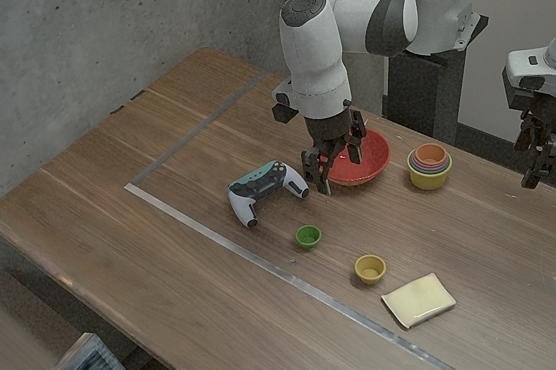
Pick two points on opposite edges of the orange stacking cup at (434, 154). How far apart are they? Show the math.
True size ≈ 6.0 cm
Opposite edges: (415, 154), (446, 154)
Size in pixels = 446 − 415 = 31 px
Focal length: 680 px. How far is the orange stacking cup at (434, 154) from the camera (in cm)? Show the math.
Distance = focal length × true size ÷ size in pixels = 680 × 6.0 ÷ 31 = 131.6 cm
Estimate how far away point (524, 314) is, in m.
1.15
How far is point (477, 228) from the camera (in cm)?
128.9
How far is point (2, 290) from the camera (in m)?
1.56
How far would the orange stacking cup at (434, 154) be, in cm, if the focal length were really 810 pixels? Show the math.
Distance = focal length × true size ÷ size in pixels = 810 × 6.0 ÷ 31 = 156.8 cm
